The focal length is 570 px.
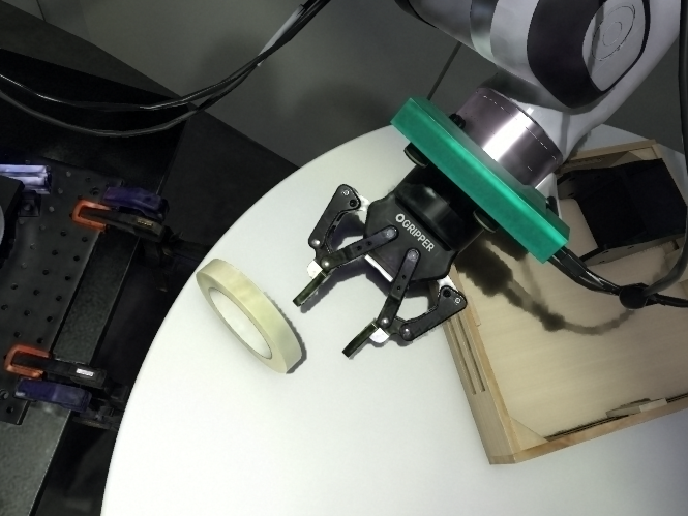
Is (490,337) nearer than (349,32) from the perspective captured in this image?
Yes

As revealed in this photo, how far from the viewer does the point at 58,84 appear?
29.45 inches

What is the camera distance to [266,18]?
1355mm

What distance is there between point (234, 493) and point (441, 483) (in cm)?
18.6

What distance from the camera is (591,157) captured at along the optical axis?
63.1 centimetres

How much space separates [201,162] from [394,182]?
127.2 cm

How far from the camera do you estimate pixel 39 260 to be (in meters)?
0.646

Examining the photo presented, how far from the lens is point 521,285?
2.003ft

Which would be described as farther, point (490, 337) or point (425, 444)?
point (490, 337)

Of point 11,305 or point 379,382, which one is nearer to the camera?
point 379,382

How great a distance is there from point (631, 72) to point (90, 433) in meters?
1.457

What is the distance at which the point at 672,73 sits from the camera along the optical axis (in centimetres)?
98.6

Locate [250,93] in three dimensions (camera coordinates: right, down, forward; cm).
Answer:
(-27.0, -47.7, 163.8)

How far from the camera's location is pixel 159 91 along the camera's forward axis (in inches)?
72.28

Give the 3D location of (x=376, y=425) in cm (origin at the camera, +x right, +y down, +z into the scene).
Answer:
(3.0, 15.5, 52.7)

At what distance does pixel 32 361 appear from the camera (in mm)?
584

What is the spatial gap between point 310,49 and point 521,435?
1.115 m
